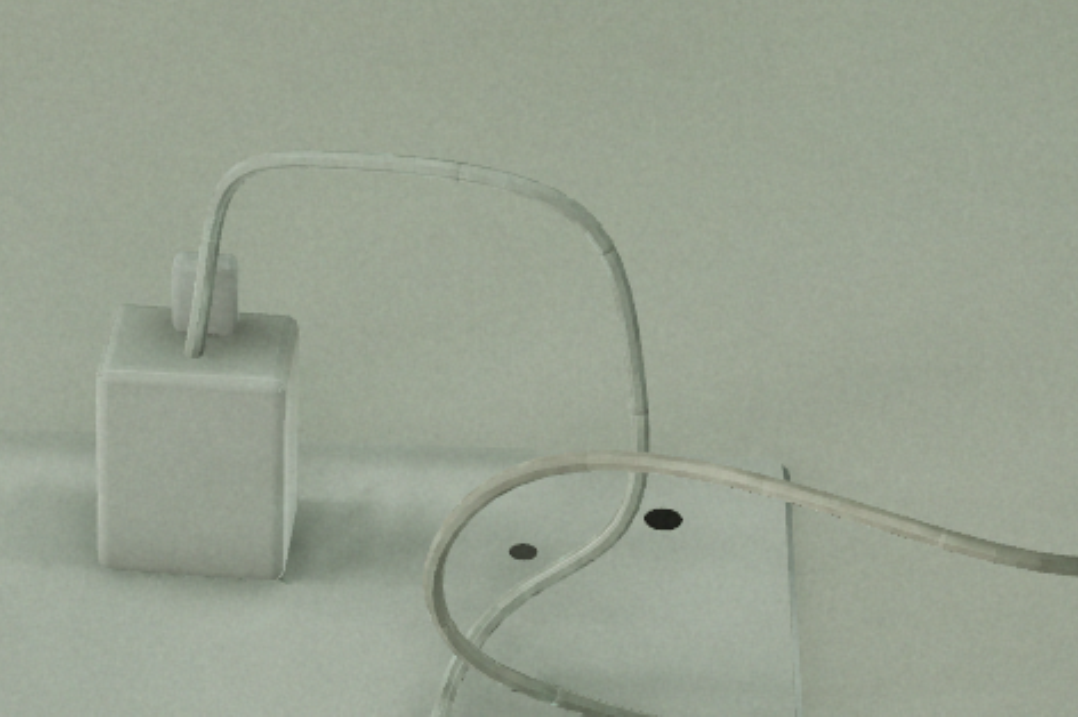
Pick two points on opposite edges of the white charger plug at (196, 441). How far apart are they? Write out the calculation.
True span ≈ 4.4 cm
Endpoints: (96, 439), (296, 444)
Span in pixels = √((296 - 96)² + (444 - 439)²) = 200 px
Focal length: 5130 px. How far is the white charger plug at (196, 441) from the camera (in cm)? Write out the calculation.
Depth = focal length · true span / span in pixels = 5130 · 4.4 / 200 = 112.9 cm
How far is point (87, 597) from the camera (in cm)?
110.4
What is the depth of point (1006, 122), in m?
1.292
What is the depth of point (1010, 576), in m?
1.126
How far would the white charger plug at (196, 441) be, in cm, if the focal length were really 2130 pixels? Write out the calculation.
Depth = focal length · true span / span in pixels = 2130 · 4.4 / 200 = 46.9 cm
